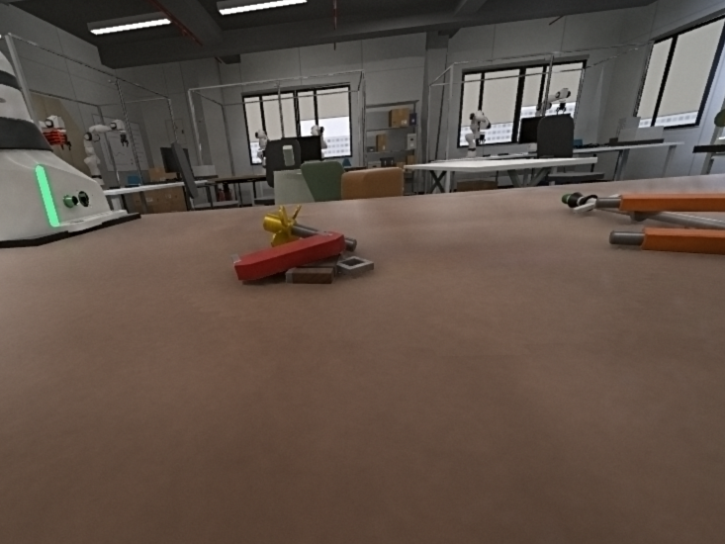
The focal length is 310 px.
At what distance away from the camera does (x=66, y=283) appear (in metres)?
0.180

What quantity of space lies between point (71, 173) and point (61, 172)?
0.020 meters

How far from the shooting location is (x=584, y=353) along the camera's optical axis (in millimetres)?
114

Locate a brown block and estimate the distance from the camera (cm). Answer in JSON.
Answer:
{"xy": [324, 267], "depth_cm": 17.9}

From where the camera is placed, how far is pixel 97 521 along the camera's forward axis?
0.173 feet

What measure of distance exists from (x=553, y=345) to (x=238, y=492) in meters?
0.108

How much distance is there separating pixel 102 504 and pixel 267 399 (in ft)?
0.139

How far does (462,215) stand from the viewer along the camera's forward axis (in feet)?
1.197

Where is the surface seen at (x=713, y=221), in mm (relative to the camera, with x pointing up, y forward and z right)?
(34, 252, 226)

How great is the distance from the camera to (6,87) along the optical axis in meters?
0.293

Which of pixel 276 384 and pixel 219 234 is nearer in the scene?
pixel 276 384

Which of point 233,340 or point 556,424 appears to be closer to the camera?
point 556,424

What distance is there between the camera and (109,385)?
89 millimetres

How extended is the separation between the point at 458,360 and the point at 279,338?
65 millimetres

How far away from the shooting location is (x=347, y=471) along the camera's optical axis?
2.68 inches

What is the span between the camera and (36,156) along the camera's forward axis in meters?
0.322

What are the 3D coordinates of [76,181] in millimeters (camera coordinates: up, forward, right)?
(133, 380, -422)

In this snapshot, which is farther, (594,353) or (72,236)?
(72,236)
